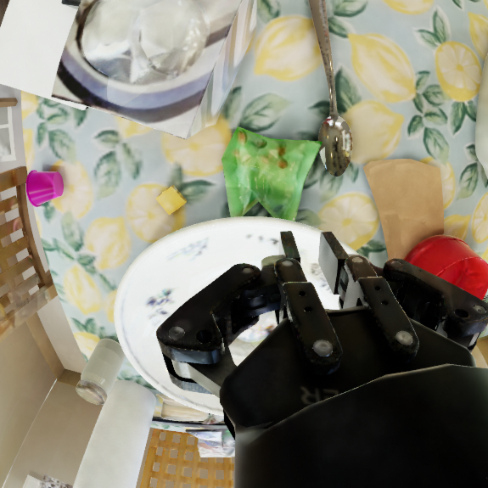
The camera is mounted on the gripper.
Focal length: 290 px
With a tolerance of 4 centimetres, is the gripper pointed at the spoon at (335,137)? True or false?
false
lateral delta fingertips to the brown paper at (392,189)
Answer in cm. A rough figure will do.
For the brown paper at (392,189): 13 centimetres to the right.
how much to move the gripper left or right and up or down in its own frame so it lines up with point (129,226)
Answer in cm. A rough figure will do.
Aligning the claw with point (129,226) in the gripper's frame takes 18 centimetres to the left and 5 centimetres down.
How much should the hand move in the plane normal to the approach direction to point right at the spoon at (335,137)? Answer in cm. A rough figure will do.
To line the gripper up with the spoon at (335,137) in its own frame, it should move 6 centimetres to the right and 6 centimetres up.
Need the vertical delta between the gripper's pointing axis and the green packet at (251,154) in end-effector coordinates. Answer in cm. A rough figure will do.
That's 4 centimetres up, gripper frame.
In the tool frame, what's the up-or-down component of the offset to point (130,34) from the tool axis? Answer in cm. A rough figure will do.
You need 13 centimetres up.
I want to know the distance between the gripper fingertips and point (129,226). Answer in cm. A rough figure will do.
That's about 24 centimetres.
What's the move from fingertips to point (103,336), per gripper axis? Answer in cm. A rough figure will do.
Shift 28 centimetres to the left, 24 centimetres down and 15 centimetres forward.
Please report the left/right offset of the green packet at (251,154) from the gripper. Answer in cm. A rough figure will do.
Close to 3 centimetres to the left.
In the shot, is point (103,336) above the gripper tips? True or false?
False.
